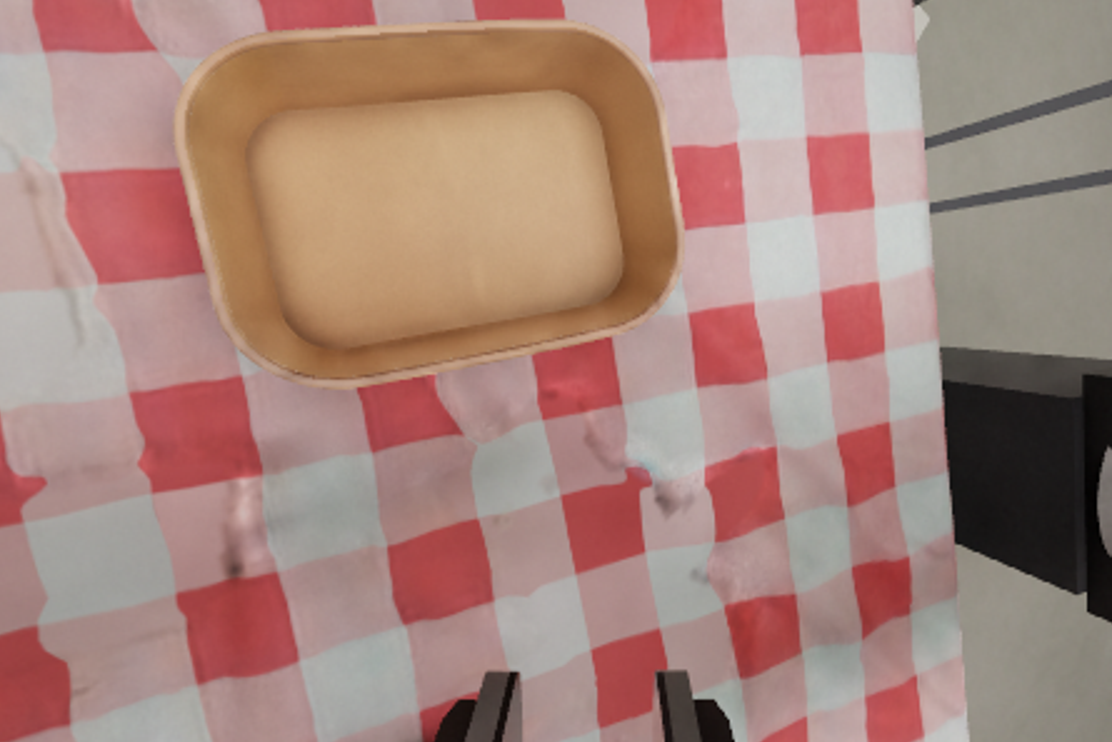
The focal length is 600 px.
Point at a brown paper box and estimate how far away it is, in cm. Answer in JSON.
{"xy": [531, 158], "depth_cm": 26.3}
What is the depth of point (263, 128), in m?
0.229
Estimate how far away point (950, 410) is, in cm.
49.6
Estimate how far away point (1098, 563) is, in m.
0.412
